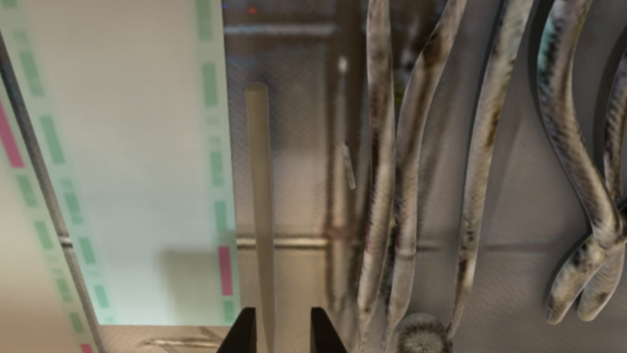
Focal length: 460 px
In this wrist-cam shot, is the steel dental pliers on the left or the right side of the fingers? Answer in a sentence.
In this image, the steel dental pliers sit on the gripper's right.
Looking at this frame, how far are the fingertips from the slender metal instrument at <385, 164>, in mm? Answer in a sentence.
The gap from the gripper tips to the slender metal instrument at <385, 164> is around 50 millimeters.
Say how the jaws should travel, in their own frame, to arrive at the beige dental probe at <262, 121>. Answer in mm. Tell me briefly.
You'd move 5 millimeters left, 53 millimeters up and 13 millimeters forward.
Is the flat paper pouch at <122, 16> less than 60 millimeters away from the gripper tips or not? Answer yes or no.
No.
